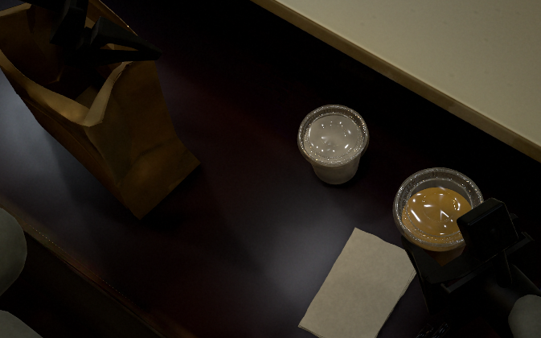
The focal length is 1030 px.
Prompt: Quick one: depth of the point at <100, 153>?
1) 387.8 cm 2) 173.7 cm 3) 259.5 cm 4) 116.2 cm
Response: 4

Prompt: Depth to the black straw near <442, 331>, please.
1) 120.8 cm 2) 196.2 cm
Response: 1

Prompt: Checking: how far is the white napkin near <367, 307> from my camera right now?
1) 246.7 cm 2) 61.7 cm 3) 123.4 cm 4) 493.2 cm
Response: 3

